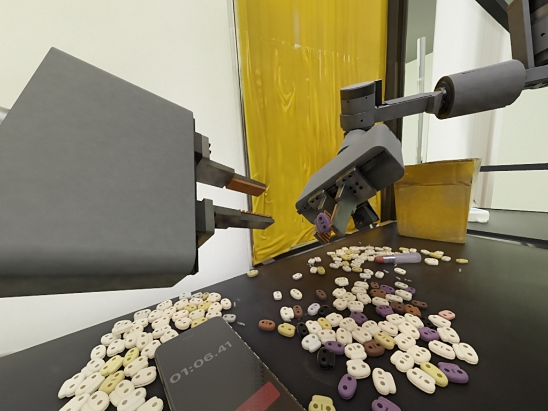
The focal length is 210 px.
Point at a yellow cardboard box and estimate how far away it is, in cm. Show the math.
Position in the image: (428, 187)
Opposite edges: (429, 239), (439, 160)
Apparent size = √((439 − 429)² + (239 − 160)²) = 80 px
Physical size ≈ 19.1 cm
Depth = focal length × physical size ÷ apparent size = 210 × 19.1 ÷ 80 = 50.1 cm
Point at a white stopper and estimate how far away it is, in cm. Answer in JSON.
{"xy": [412, 332], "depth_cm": 22.2}
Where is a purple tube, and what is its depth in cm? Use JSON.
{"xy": [388, 259], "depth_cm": 38.3}
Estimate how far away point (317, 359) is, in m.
0.198
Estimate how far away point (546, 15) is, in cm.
31.4
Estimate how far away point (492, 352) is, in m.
0.201
